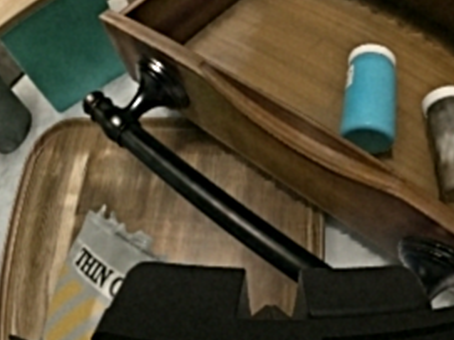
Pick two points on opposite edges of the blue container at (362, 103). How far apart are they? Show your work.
Actual size ≈ 4.0 cm
Endpoints: (343, 103), (395, 103)
Size in pixels = 395 - 343 = 52 px
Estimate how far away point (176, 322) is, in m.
0.035
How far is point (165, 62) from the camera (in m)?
0.199
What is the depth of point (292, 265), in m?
0.163
